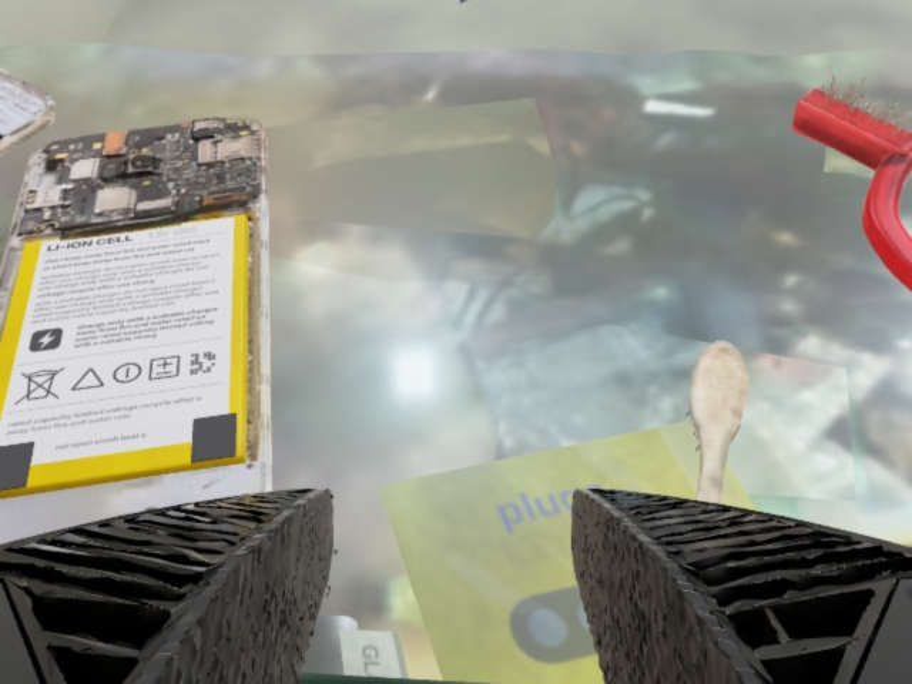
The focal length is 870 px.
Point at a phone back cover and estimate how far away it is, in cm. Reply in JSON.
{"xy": [20, 137], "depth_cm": 29.5}
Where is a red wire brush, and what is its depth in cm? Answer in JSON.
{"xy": [831, 120], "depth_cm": 27.1}
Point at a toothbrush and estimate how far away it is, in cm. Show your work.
Position in the image: (708, 396)
Edges: (690, 418), (739, 424)
Size in pixels = √((739 − 690)² + (424 − 418)²) = 49 px
Real size ≈ 1.1 cm
Depth = focal length × real size / size in pixels = 870 × 1.1 / 49 = 19.5 cm
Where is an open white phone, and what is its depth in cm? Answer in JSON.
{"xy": [136, 341], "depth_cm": 23.0}
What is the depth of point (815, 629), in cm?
7.3
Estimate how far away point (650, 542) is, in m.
0.09
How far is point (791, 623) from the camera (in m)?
0.07
